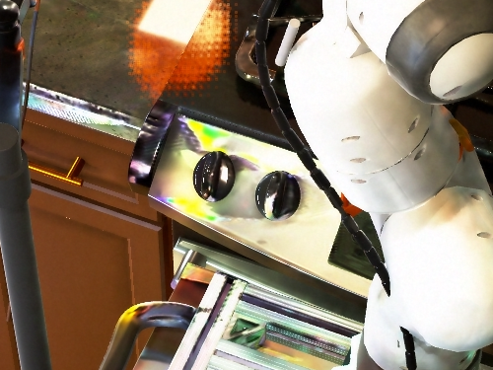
### width check, the stove knob at (283,191) vs 0.03 metres: is it wider
(A) No
(B) Yes
B

### In this picture, how far from the camera is the stove knob at (283,191)?
(A) 2.36 metres
(B) 0.49 metres
(C) 0.22 metres
(D) 1.08 metres
A

